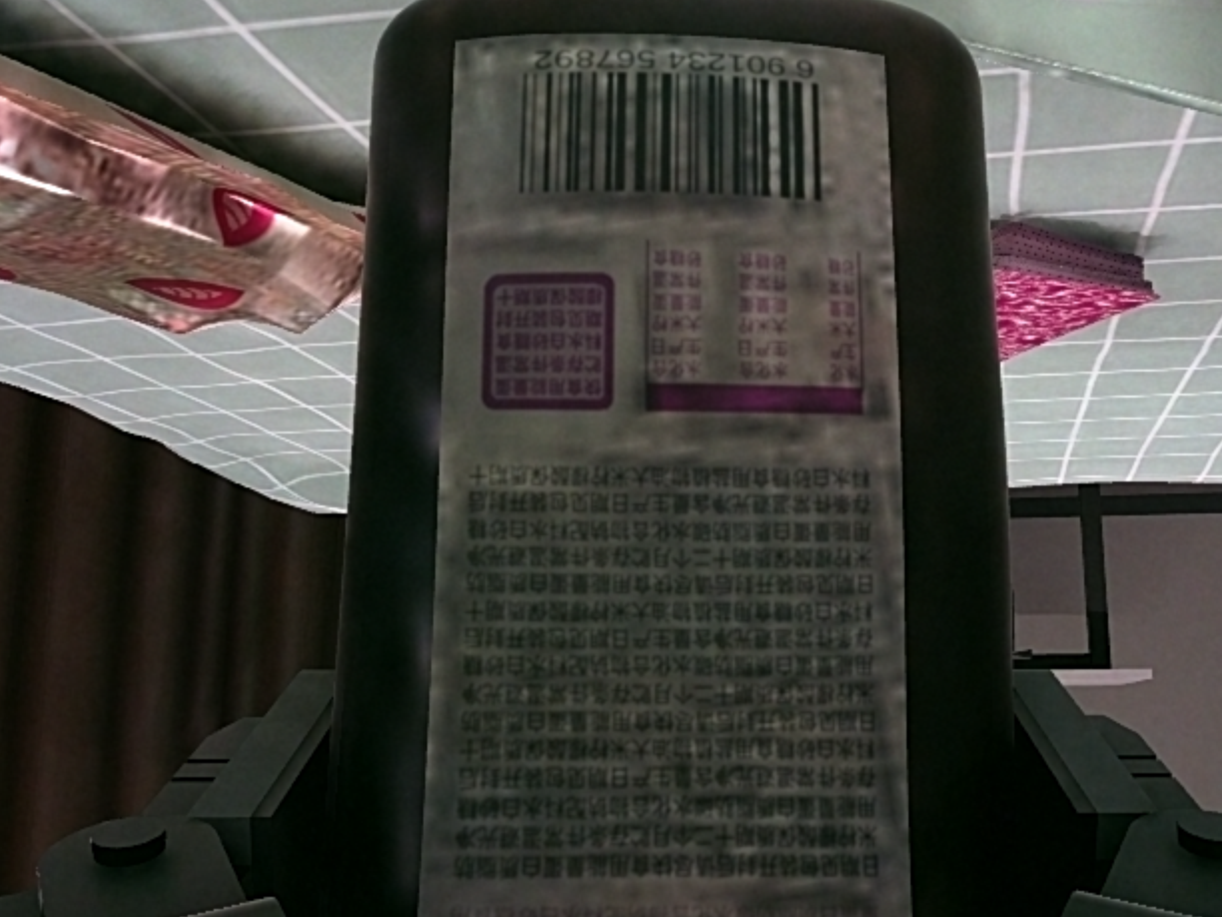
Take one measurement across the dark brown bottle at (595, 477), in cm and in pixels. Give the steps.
Real size: about 6.0 cm
Opposite edges: (349, 477), (1008, 477)
Size in pixels = 1008 - 349 = 659 px
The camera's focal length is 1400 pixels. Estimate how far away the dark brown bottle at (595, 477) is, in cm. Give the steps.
Depth = focal length * real size / size in pixels = 1400 * 6.0 / 659 = 12.7 cm
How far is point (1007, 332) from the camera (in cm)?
45.1
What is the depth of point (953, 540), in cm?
12.6
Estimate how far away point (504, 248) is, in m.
0.127
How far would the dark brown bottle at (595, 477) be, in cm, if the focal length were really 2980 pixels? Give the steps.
Depth = focal length * real size / size in pixels = 2980 * 6.0 / 659 = 27.1 cm
